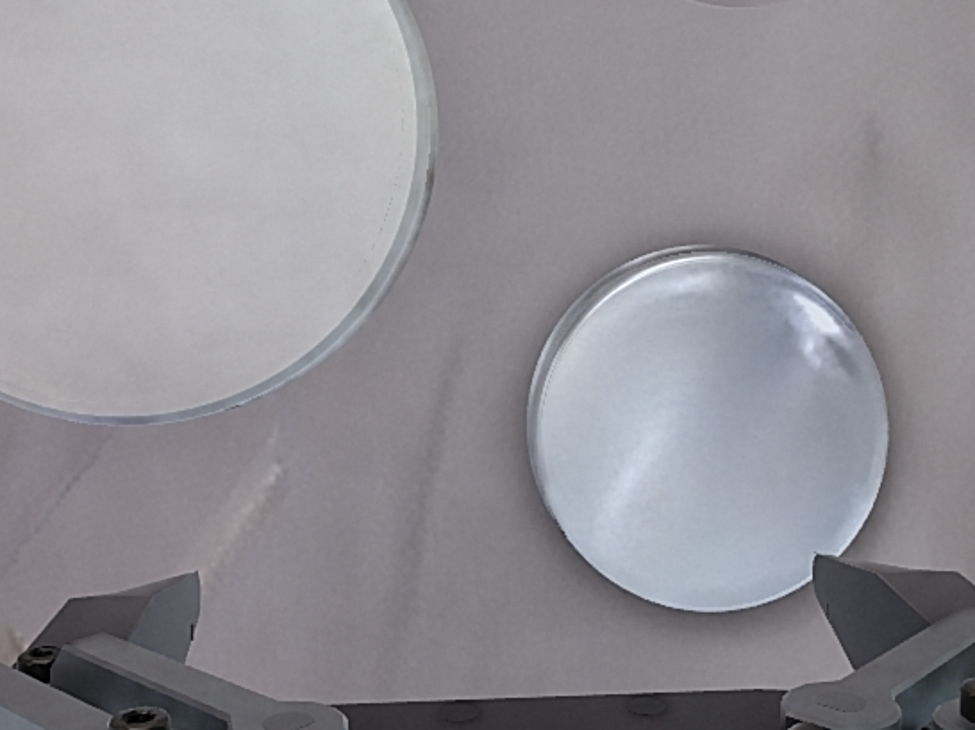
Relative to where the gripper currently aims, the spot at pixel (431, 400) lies 13 mm left and 11 mm up.
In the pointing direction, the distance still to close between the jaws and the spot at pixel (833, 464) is 95 mm.
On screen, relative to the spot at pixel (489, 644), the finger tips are higher.
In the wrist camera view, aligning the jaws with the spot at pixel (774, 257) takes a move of 78 mm right and 49 mm up.
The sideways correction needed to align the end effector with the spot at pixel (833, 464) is 91 mm right.
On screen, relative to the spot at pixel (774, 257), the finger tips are lower.
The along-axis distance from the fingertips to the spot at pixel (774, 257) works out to 109 mm.
